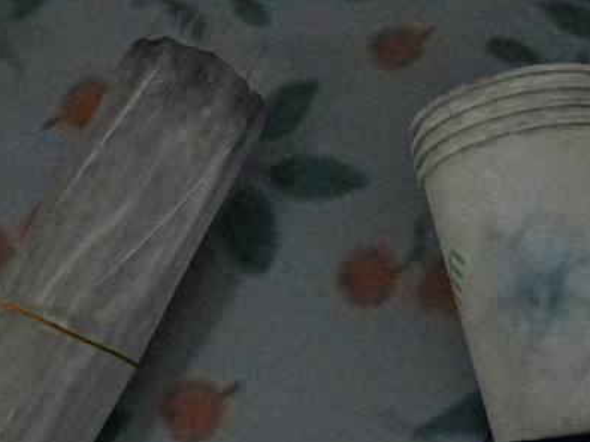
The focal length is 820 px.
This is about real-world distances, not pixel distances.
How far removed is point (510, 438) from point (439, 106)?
10.0 centimetres

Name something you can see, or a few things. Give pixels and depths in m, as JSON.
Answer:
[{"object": "stacked white paper cups", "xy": [544, 296], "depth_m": 0.221}]

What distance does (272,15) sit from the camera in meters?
0.34

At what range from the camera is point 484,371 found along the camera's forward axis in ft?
0.77

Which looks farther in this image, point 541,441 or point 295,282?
point 295,282

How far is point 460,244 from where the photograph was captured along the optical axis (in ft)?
0.79

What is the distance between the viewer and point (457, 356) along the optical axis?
0.897ft

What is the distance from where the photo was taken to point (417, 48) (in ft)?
1.07

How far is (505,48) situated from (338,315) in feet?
0.42

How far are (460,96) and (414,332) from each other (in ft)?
0.28

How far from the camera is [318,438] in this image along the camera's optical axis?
0.888ft

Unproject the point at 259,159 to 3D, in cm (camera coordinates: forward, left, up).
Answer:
(31.6, 1.3, 2.4)

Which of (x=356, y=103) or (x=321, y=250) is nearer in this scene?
(x=321, y=250)

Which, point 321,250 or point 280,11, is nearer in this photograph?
point 321,250

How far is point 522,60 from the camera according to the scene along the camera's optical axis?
31.8 cm

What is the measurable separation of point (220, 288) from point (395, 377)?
2.77 inches

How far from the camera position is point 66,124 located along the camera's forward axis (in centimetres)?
33.2

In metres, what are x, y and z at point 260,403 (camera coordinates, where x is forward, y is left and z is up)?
(0.278, 0.011, -0.062)
